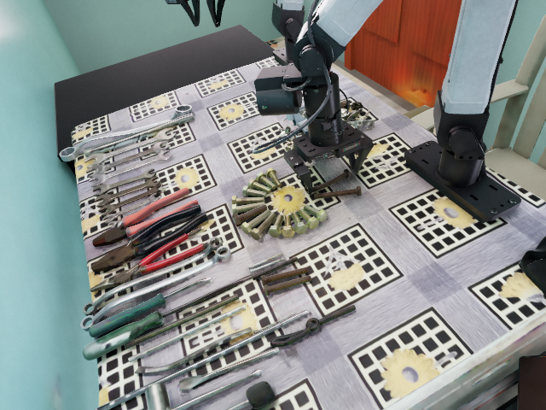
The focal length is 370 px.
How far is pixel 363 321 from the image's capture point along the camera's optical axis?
1.621ft

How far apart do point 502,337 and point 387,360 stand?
0.624 ft

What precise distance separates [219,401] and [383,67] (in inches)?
82.68

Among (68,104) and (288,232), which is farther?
(68,104)

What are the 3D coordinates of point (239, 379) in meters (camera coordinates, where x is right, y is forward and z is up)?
(-0.042, 0.463, -0.218)

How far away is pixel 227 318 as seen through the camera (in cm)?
52.9

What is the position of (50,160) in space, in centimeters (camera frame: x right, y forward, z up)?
(-60.6, 100.9, 12.2)

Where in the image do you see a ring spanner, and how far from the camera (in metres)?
[100,301], 0.565 metres

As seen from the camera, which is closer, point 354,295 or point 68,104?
point 354,295

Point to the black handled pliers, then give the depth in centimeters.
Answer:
(114, 257), 62.8 centimeters

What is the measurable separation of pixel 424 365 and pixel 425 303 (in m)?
0.09

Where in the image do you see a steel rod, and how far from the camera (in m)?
[132, 358], 0.499 m

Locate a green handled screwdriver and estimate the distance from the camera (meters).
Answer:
(134, 330), 0.514 meters

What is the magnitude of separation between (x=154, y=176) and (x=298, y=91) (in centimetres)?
37.7

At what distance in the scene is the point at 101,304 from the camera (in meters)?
0.58

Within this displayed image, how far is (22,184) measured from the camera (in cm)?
75.4

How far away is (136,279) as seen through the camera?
22.93 inches

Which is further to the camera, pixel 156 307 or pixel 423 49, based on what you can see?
pixel 423 49

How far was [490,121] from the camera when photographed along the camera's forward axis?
1615 mm

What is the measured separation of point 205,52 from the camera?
143.7cm

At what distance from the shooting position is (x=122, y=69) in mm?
1433

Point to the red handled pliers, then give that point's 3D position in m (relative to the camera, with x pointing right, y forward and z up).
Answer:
(138, 269), at (-0.218, 0.602, -0.105)
